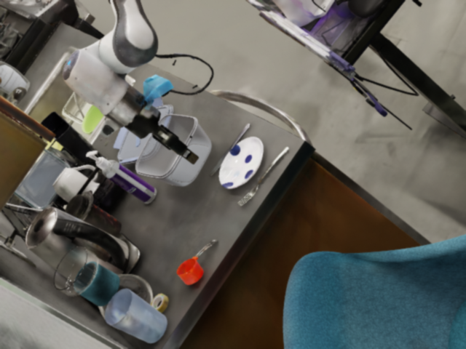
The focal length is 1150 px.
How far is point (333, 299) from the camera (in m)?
2.486
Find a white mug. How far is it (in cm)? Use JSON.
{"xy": [70, 179], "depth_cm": 294.6}
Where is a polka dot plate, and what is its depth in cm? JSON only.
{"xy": [247, 153], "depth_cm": 270.2}
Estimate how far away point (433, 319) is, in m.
2.578
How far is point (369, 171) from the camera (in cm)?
376.3
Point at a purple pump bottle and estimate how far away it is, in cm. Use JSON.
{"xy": [140, 193], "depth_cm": 287.8}
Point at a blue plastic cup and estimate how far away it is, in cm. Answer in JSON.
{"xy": [124, 301], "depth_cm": 258.2}
